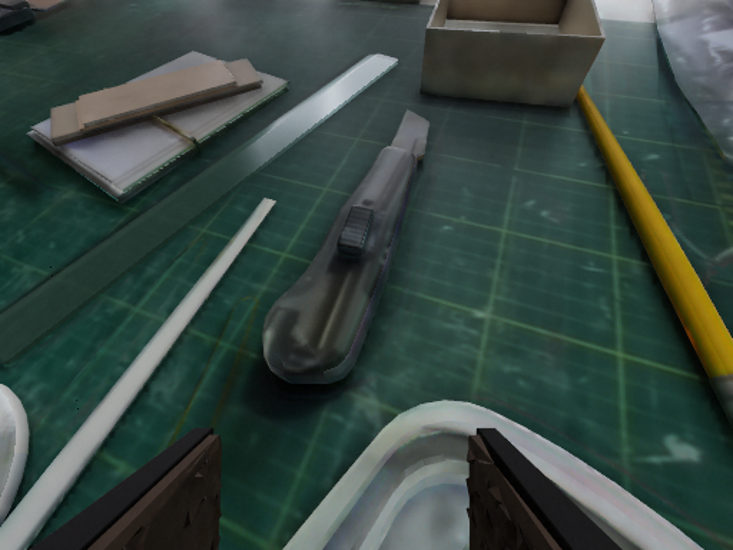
In the tool frame, the up-or-down offset from the tool line to the ruler at pixel <55, 297> is 3.8 centimeters up.
The gap between the jaw tips and the yellow paintbrush at pixel <699, 324> is about 14.2 centimeters.
Relative to the gripper, the long thin white strip at pixel <68, 460> is on the left.
Measured against the claw, the ruler at pixel <55, 297> lies left.
In the wrist camera image, pointing straight at the spot at pixel <586, 507> requires the gripper to move down.
